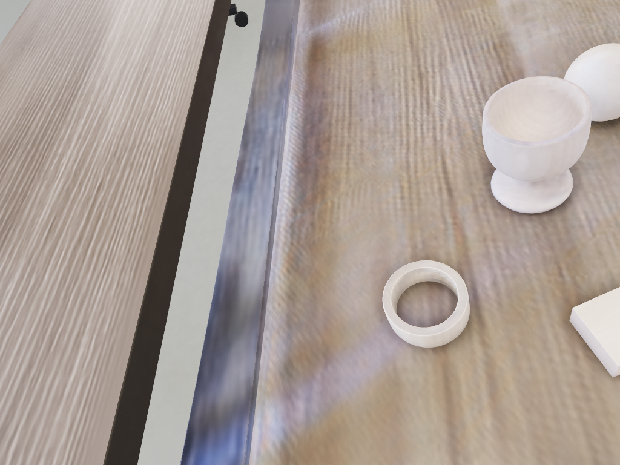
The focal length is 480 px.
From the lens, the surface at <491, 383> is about 0.220 metres away.
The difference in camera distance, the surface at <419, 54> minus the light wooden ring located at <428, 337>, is 0.141 metres.
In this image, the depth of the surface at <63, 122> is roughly 0.210 metres.
